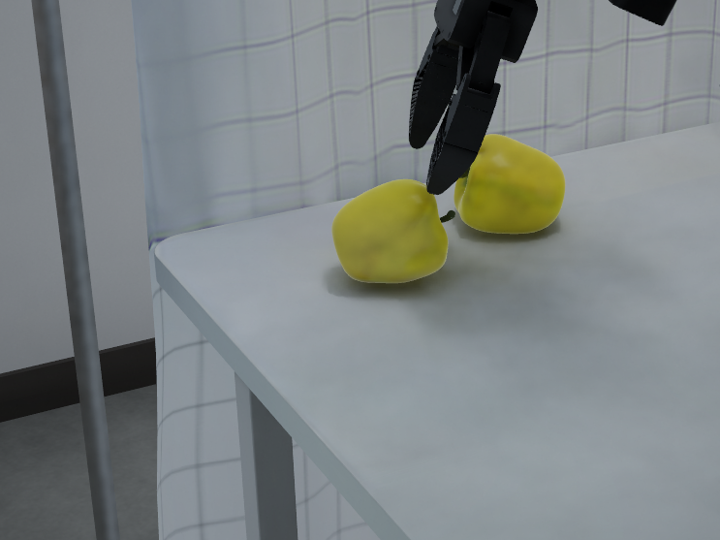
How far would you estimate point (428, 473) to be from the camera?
38.51 inches

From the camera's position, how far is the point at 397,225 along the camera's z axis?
1.189 meters

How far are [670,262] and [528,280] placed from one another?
0.118 metres

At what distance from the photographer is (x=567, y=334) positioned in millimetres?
1140

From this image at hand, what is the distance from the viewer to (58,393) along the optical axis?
256.5cm

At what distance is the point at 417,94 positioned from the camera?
48.74 inches

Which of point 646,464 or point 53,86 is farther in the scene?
point 53,86

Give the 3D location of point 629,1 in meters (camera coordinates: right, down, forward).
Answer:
(0.196, -0.195, 1.144)

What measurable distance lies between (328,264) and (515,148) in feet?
0.592

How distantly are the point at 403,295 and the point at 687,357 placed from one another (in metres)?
0.227

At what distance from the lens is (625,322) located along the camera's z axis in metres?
1.155

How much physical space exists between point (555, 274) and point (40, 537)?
1.233 metres

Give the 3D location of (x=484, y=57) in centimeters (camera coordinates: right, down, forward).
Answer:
(8.8, -15.0, 111.6)

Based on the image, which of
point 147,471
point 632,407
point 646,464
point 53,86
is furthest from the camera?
point 147,471

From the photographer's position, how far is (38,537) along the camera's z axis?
2244 mm

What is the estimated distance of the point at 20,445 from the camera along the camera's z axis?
247.5 cm

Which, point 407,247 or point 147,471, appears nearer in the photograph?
point 407,247
